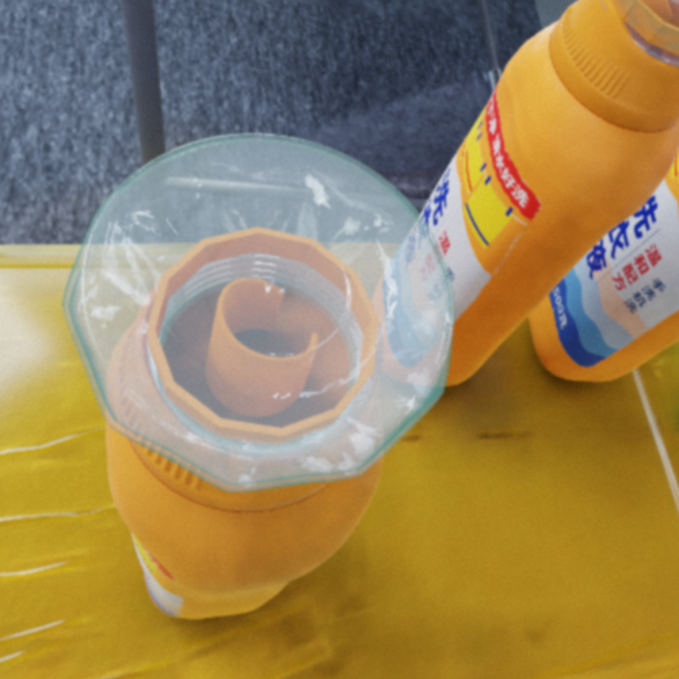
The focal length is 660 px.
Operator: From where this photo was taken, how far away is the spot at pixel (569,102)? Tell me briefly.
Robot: Somewhere near 0.223 metres.
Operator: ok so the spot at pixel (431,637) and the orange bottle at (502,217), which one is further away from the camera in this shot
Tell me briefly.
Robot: Looks like the spot at pixel (431,637).
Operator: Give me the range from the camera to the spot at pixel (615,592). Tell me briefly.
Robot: 0.404 metres from the camera.
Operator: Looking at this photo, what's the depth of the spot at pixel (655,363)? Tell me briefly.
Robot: About 0.488 metres from the camera.
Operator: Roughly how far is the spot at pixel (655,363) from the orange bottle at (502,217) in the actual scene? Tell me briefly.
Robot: Around 0.289 metres, point to point.
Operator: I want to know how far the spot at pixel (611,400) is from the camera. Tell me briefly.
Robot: Close to 0.461 metres.
